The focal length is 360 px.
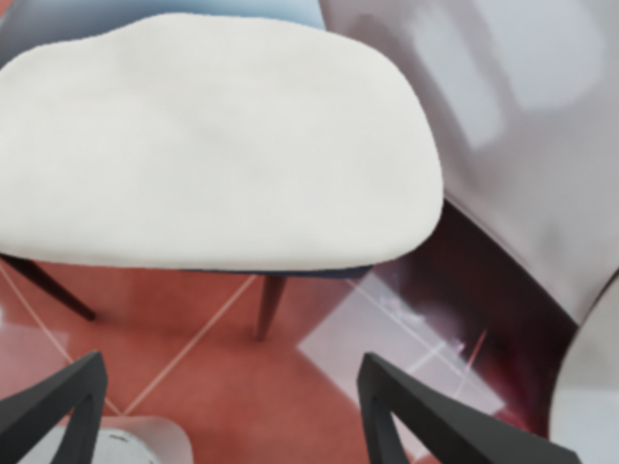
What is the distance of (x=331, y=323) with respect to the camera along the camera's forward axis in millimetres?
566

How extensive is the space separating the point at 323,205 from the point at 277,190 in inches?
0.91

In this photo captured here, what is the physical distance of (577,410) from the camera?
1.653 feet

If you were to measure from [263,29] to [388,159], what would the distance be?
128 mm

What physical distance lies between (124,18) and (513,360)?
2.658 ft

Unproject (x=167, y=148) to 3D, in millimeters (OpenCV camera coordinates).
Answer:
(-63, -39, 151)

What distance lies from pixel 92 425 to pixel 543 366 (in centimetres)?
79.6

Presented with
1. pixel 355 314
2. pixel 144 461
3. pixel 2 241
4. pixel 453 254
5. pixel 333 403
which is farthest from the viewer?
pixel 453 254

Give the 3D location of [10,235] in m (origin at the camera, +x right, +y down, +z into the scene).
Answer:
(-0.142, 0.000, 0.131)

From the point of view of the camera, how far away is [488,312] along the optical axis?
63.4 centimetres

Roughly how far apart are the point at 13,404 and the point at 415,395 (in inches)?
3.73

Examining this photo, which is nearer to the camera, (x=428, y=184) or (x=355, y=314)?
(x=428, y=184)

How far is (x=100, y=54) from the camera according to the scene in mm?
183

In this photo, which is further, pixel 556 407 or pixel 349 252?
pixel 556 407

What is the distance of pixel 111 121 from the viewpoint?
0.151m

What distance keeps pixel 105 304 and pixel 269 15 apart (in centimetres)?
48.0

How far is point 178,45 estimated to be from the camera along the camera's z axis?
188 mm

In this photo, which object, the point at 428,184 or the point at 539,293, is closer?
the point at 428,184

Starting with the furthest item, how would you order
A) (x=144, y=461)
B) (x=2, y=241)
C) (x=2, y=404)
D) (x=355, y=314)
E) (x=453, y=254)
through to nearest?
(x=453, y=254), (x=355, y=314), (x=144, y=461), (x=2, y=241), (x=2, y=404)

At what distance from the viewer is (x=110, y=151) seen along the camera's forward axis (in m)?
0.145

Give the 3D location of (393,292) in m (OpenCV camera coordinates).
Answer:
(0.147, 0.102, 0.611)

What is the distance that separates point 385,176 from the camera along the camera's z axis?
0.181 meters

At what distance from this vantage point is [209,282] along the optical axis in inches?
21.85
